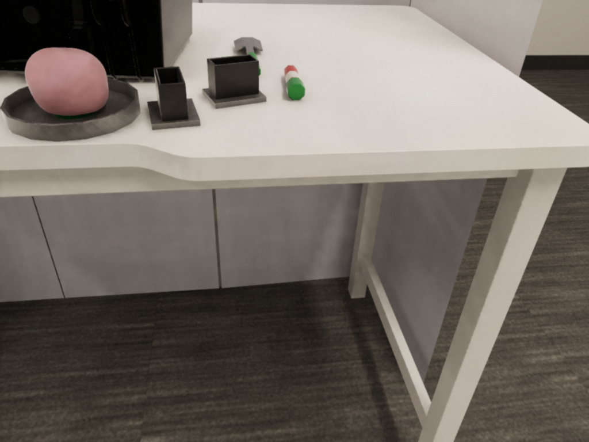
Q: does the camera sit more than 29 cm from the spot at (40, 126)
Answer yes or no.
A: Yes
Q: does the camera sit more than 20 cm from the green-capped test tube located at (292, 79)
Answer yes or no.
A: Yes
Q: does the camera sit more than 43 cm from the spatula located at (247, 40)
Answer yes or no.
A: Yes
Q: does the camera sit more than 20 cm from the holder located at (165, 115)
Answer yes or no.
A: Yes
